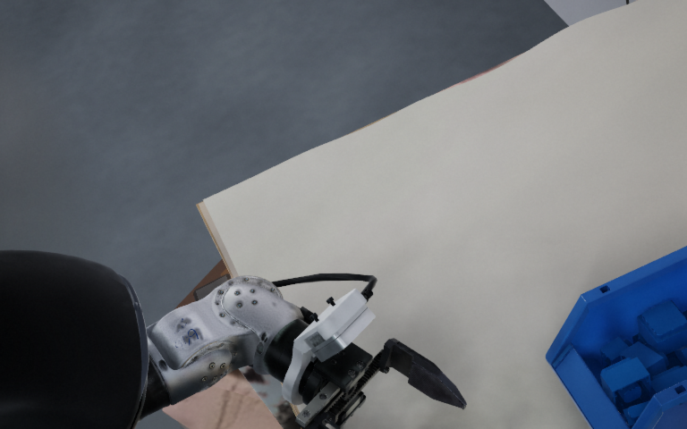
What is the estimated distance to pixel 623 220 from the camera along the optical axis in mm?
1093

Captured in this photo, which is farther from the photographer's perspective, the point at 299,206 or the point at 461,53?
the point at 461,53

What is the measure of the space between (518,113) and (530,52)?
3.72 inches

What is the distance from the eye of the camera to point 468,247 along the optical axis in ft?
3.66

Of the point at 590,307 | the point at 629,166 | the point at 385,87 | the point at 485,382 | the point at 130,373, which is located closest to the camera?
the point at 130,373

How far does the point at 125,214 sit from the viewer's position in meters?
2.45

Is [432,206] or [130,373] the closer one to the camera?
[130,373]

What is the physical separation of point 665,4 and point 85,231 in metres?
1.46

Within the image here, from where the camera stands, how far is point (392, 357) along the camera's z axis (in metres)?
0.98

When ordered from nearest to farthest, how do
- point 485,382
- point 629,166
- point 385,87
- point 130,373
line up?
1. point 130,373
2. point 485,382
3. point 629,166
4. point 385,87

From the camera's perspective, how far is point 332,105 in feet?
8.30

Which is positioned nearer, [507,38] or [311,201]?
[311,201]

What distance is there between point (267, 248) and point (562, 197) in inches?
11.02

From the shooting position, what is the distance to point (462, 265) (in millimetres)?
1103

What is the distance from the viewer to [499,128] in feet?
3.99

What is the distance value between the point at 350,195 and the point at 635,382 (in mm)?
382

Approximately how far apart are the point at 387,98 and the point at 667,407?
5.533 feet

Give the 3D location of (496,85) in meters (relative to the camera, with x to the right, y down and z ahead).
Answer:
(0.155, -0.132, 1.261)

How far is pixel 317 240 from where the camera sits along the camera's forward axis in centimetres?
116.9

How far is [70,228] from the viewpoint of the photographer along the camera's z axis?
2.46m

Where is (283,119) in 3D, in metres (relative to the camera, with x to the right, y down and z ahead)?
(-0.124, -0.195, 2.537)

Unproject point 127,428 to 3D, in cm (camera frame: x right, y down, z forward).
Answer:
(-8.3, 8.2, 47.6)

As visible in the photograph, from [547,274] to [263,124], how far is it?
1.53 metres
